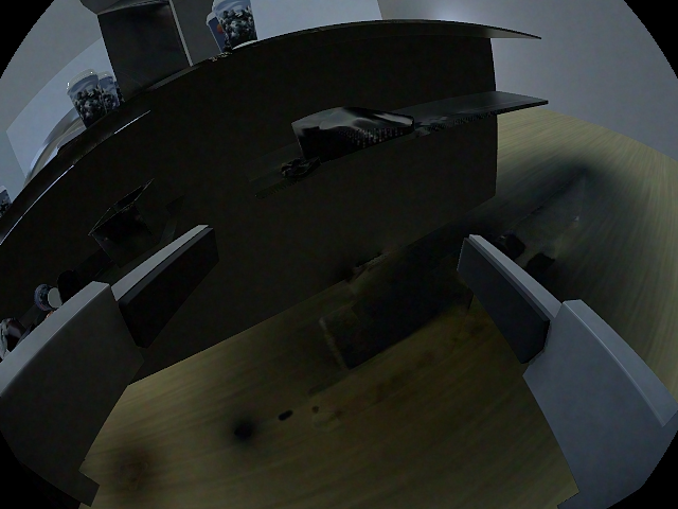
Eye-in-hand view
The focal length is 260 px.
* **nearer of pixel 182,266 and the black container @ 132,225:** Pixel 182,266.
* **farther from lens, the cup @ 232,24 or pixel 538,303:** The cup @ 232,24.
* **distance camera to pixel 158,231:** 0.542 metres.
